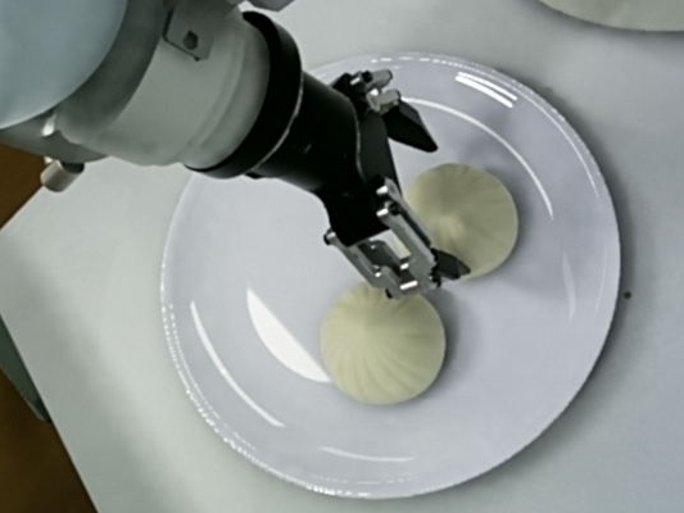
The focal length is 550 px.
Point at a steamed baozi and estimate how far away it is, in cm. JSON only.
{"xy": [377, 364], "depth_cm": 32.1}
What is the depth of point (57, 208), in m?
0.542
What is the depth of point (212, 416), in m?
0.375
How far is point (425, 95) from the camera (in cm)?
41.5
